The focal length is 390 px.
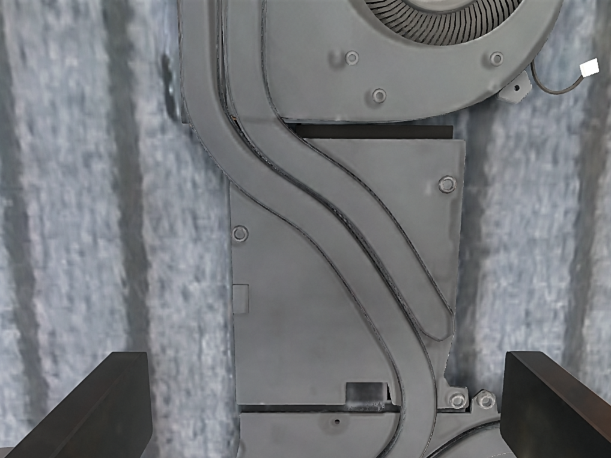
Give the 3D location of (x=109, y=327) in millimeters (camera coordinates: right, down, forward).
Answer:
(-63, 32, 126)

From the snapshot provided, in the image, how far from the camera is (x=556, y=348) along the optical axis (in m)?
0.13

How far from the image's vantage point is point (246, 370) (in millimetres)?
117

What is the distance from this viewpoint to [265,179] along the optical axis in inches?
4.22

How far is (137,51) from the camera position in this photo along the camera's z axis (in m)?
0.11

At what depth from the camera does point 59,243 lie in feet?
0.40

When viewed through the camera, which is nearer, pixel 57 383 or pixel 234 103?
pixel 234 103

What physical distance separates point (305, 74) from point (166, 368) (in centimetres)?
10.1

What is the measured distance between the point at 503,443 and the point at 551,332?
0.125 ft

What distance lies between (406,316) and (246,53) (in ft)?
0.28

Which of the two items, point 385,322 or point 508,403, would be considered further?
point 385,322

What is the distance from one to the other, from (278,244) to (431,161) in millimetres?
49

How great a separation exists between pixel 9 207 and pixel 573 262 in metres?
0.18

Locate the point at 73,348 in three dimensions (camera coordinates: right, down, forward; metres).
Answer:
(-0.076, 0.039, 0.127)

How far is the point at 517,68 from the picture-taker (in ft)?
0.34

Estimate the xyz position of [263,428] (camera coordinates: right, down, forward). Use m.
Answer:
(-0.013, 0.062, 0.120)

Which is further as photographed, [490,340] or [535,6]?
[490,340]

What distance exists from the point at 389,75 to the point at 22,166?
11.2cm

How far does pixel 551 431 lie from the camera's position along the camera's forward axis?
2.94 inches

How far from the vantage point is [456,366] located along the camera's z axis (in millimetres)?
128

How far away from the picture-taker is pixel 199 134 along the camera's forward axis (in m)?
0.11
